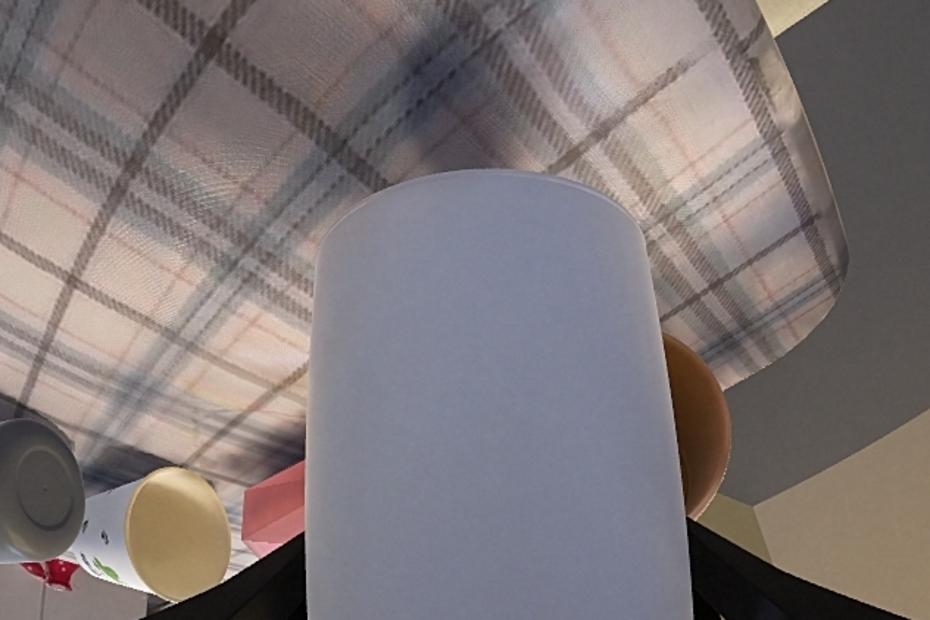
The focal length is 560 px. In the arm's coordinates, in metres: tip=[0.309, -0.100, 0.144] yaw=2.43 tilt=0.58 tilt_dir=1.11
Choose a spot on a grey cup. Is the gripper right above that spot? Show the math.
Grey cup: at (18, 466)
Spot straight below the gripper: (442, 224)
Offset right in the picture ~ -0.204 m
Offset up in the picture ~ -0.069 m
Picture right, in the arm's axes = (cos(yaw), sin(yaw)) = (cos(2.43), sin(2.43)) = (-0.757, 0.653)
Picture up, in the arm's axes = (-sin(yaw), cos(yaw)) = (-0.653, -0.757)
Move = offset right * picture right + offset up * picture up = -0.204 * (-0.757, 0.653) + (-0.069) * (-0.653, -0.757) = (0.199, -0.081) m
Goal = tip + move = (0.309, -0.100) + (0.199, -0.081) = (0.508, -0.181) m
Distance to move = sqrt(0.199**2 + (-0.081)**2) = 0.215 m
Lined up (within 0.02 m)? 0.215 >= 0.02, so no
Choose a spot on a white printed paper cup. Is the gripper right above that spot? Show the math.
White printed paper cup: at (124, 536)
Spot straight below the gripper: (442, 224)
Offset right in the picture ~ -0.172 m
Offset up in the picture ~ -0.121 m
Picture right, in the arm's axes = (cos(yaw), sin(yaw)) = (cos(2.43), sin(2.43)) = (-0.757, 0.653)
Picture up, in the arm's axes = (-sin(yaw), cos(yaw)) = (-0.653, -0.757)
Move = offset right * picture right + offset up * picture up = -0.172 * (-0.757, 0.653) + (-0.121) * (-0.653, -0.757) = (0.209, -0.021) m
Goal = tip + move = (0.309, -0.100) + (0.209, -0.021) = (0.518, -0.121) m
Distance to move = sqrt(0.209**2 + (-0.021)**2) = 0.210 m
Lined up (within 0.02 m)? 0.210 >= 0.02, so no
